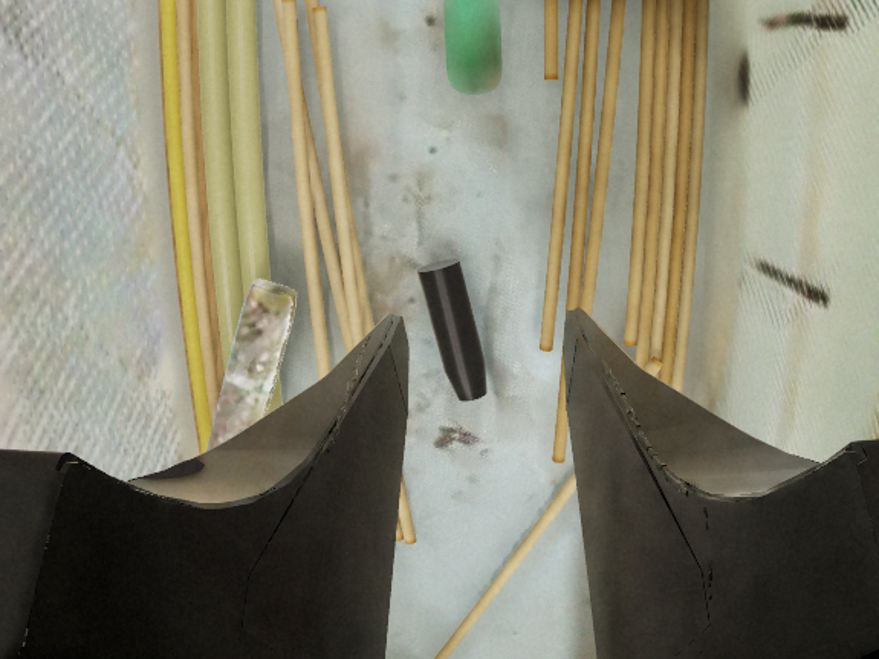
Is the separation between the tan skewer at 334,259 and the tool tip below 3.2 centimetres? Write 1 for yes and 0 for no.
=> 0
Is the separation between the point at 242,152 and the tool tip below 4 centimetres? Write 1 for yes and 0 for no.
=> 0
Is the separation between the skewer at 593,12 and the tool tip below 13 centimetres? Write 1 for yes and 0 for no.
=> 1
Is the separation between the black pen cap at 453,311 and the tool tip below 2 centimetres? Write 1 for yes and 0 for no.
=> 0
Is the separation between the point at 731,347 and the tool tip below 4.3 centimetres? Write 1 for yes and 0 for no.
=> 0
